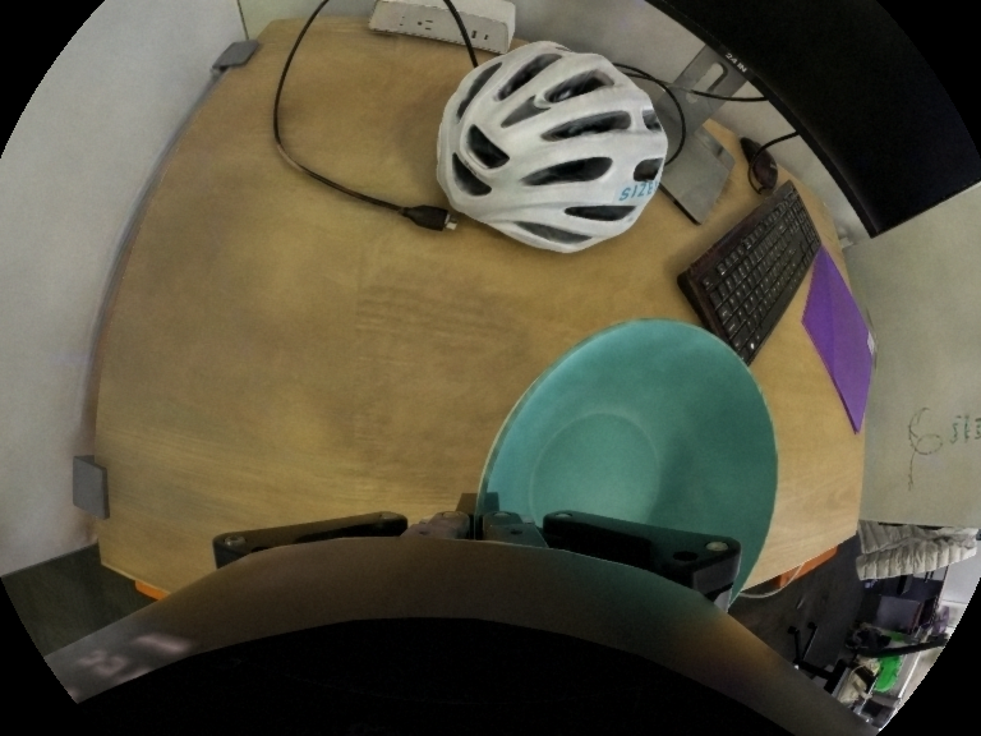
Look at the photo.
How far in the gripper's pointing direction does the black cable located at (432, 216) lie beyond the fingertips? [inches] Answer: 4.6 in.
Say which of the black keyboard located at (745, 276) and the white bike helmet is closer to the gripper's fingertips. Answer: The white bike helmet.
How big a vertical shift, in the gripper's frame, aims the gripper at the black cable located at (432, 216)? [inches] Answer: Up 8.3 in.
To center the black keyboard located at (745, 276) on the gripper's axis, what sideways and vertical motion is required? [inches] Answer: Right 12.4 in, up 7.9 in.
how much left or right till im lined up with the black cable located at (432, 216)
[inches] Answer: Left 1.8 in.
